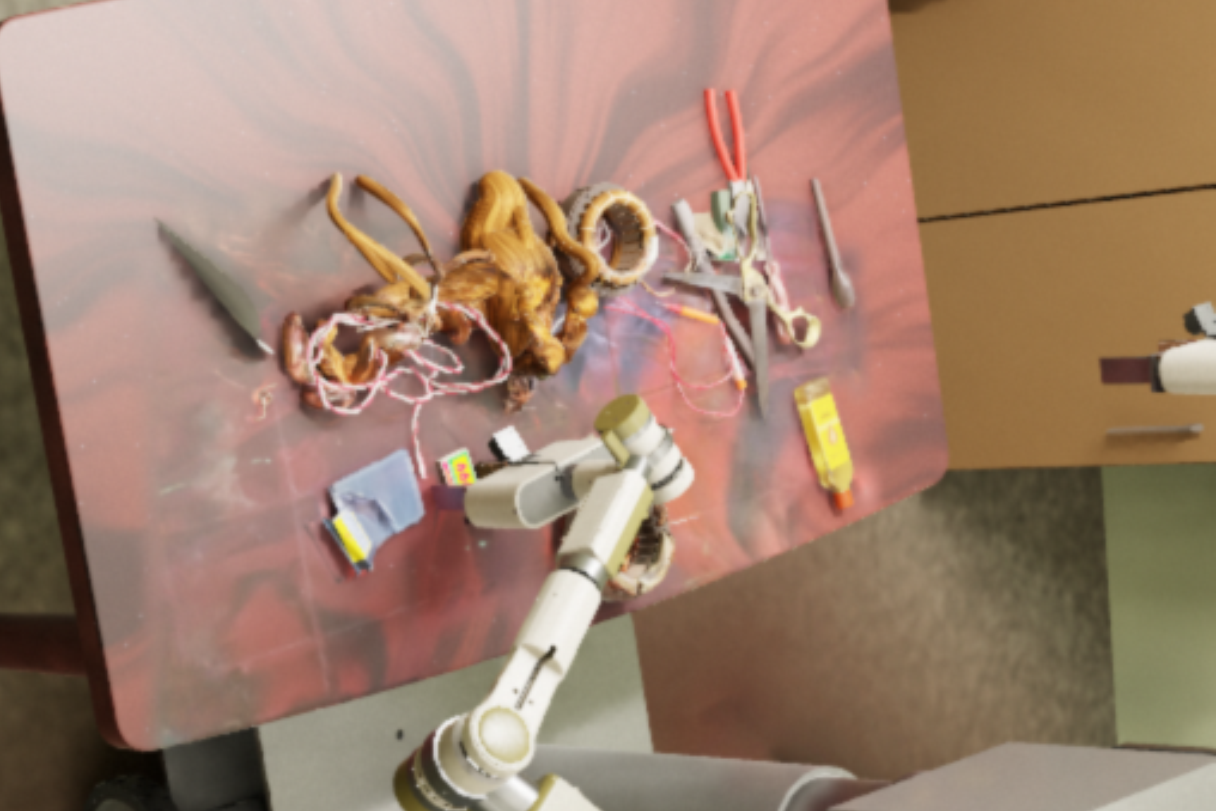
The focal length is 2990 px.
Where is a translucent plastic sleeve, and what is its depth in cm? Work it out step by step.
Pixel: (391, 484)
Opposite edges: (354, 471), (396, 533)
Size in the image = √((396 - 354)² + (533 - 471)²) = 75 px
Actual size ≈ 7.8 cm
Distance from the camera = focal length × actual size / size in the image = 2990 × 7.8 / 75 = 311.0 cm
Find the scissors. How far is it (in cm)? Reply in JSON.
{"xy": [757, 297], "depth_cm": 326.6}
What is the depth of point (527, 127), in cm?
310.5
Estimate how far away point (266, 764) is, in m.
3.381
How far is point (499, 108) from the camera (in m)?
3.082
